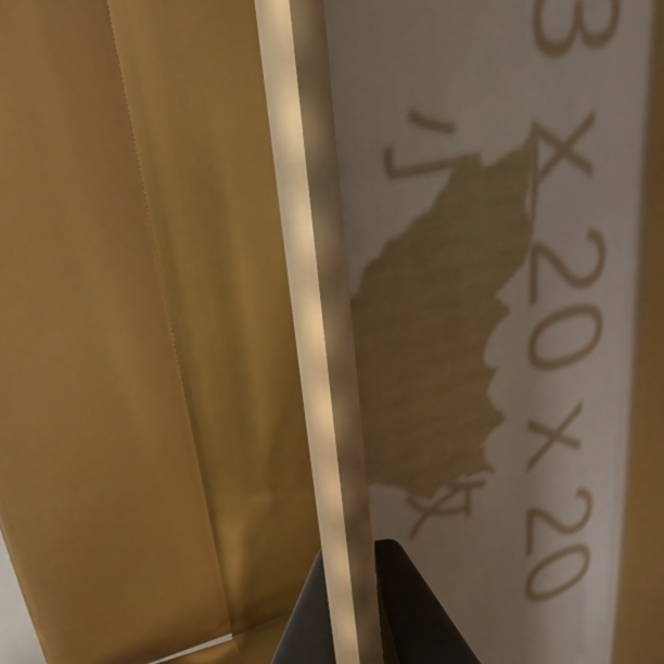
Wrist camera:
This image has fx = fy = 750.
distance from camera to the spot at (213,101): 13.1 in
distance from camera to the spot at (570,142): 6.6 in
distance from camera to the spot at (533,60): 6.1 in
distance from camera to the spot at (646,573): 9.4 in
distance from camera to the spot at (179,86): 12.7 in
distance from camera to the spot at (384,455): 6.9 in
